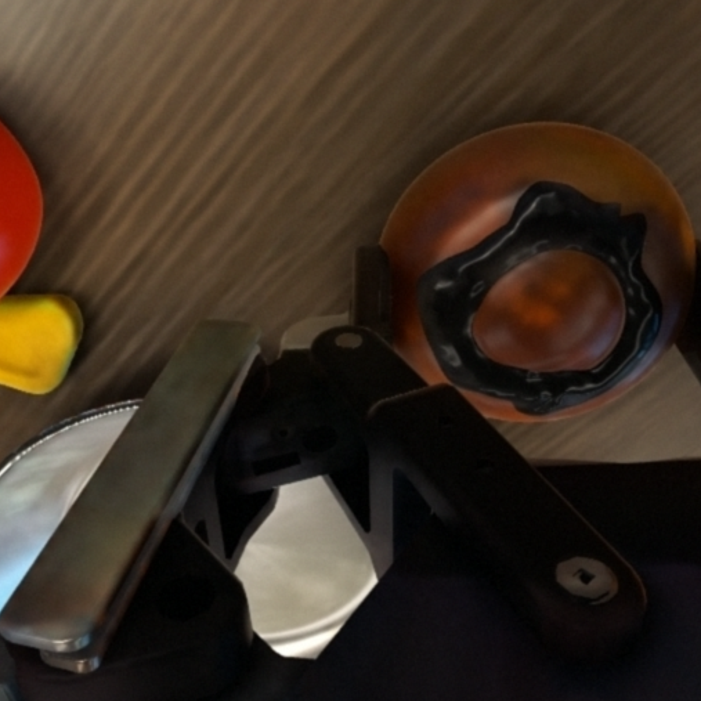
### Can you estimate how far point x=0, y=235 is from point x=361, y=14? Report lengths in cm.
8.2 centimetres

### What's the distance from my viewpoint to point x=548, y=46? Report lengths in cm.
15.7 centimetres

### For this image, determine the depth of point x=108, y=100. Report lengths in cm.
16.6 centimetres

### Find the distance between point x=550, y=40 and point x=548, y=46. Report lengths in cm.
0.1 centimetres

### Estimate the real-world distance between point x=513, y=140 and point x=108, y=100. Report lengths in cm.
8.5 centimetres

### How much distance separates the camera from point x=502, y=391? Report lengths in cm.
15.9 centimetres

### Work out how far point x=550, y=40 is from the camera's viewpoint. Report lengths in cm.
15.7 centimetres

